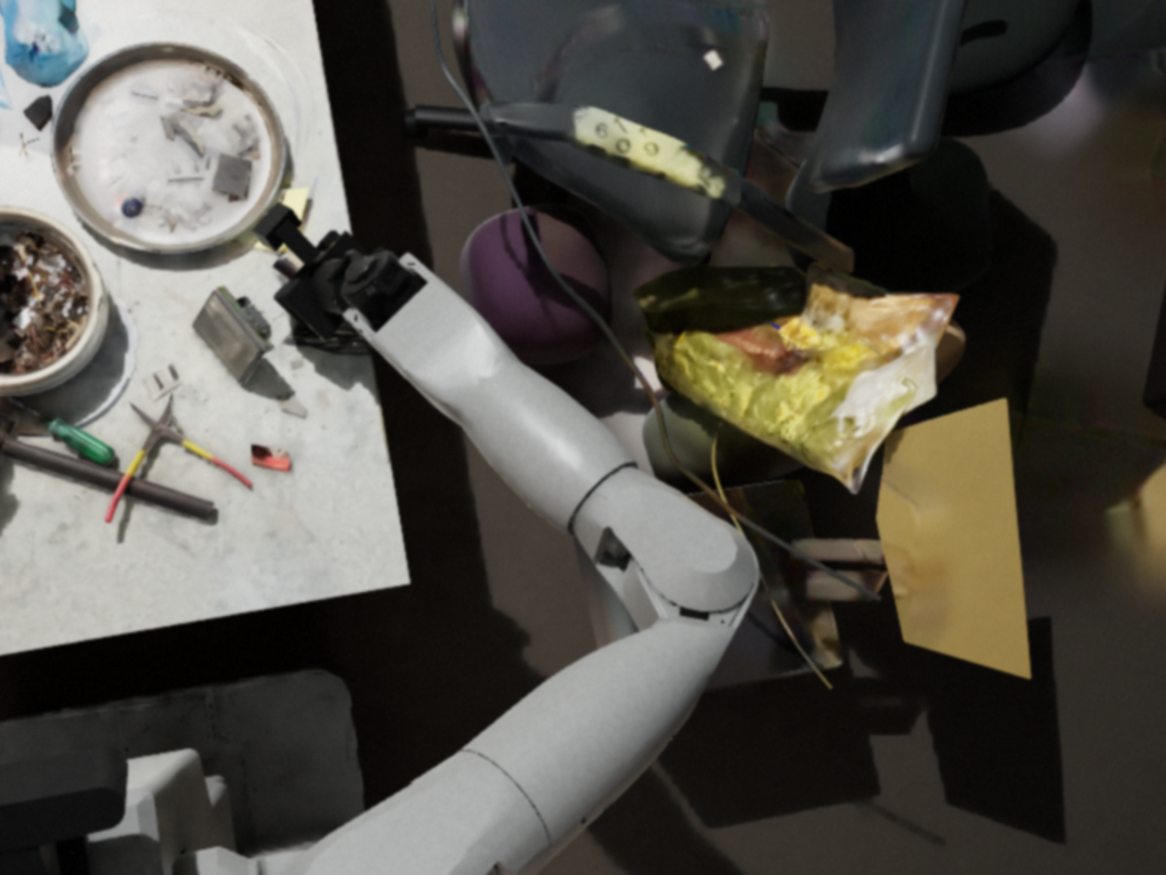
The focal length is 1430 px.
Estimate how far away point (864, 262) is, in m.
2.247
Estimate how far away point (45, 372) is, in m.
1.472
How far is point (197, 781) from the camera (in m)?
1.269
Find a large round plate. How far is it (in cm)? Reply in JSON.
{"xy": [133, 165], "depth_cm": 158.9}
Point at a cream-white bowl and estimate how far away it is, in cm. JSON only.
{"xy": [23, 218], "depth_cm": 149.2}
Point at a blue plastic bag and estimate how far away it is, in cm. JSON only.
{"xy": [52, 55], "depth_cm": 155.3}
